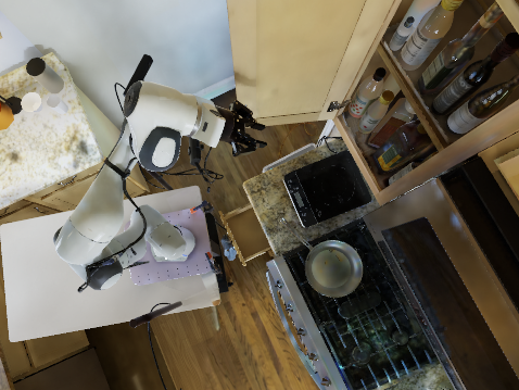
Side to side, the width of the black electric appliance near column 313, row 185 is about 36.2 cm.
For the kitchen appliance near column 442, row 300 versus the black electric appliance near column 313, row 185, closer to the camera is the kitchen appliance.
